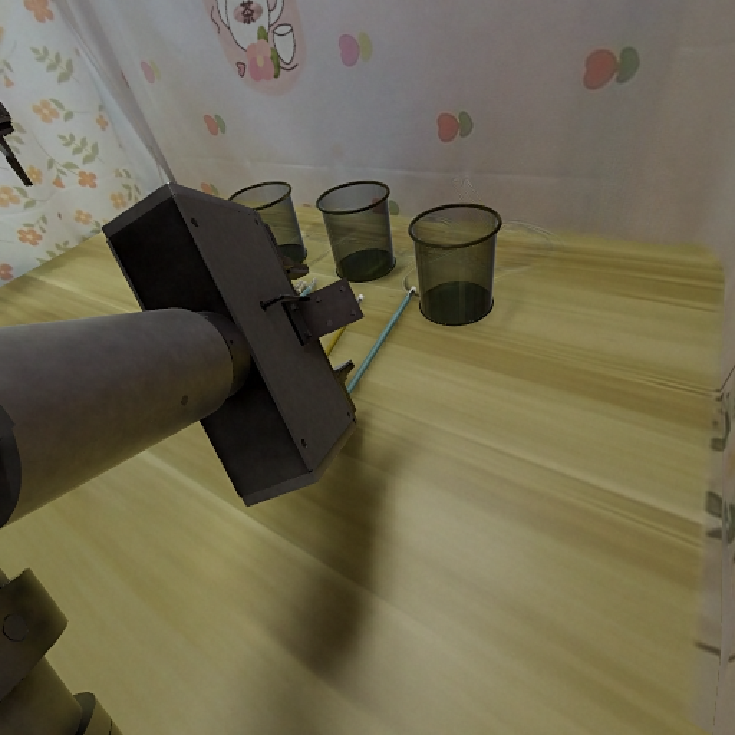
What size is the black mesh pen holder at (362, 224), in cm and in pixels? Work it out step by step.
Real span ≈ 13.0 cm
Opposite edges: (351, 182), (360, 282)
Span in the image = sqrt((360 - 351)^2 + (282 - 182)^2) = 100 px
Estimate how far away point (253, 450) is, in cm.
20.2
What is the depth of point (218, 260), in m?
0.194
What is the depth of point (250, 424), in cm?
19.9
